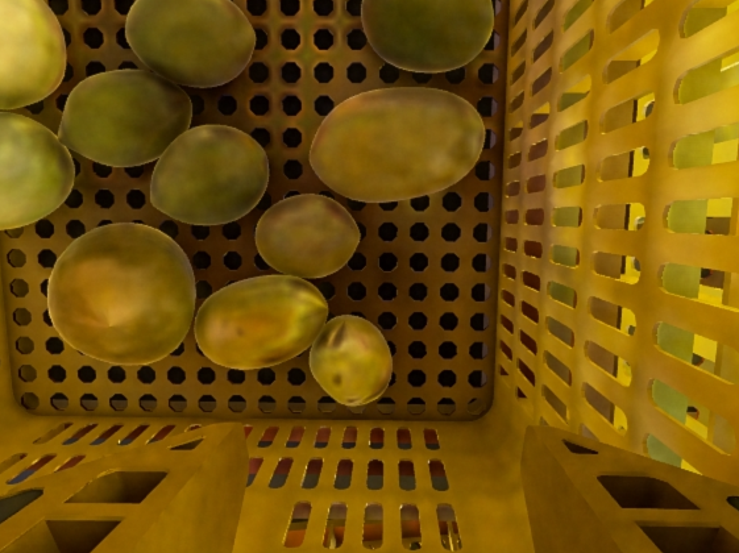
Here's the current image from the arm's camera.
From the viewpoint of this shot, is the large fruit at (136,319) under 10 inches away? Yes or no?
Yes.
Give an estimate of the distance between the point at (357,91) and the large fruit at (136,319).
6.8 inches.
Which is nearest the camera out of the point at (357,91) and the point at (177,163)?
The point at (177,163).
Measure how far the point at (177,163) and the point at (138,475) are from each other.
7.1 inches.
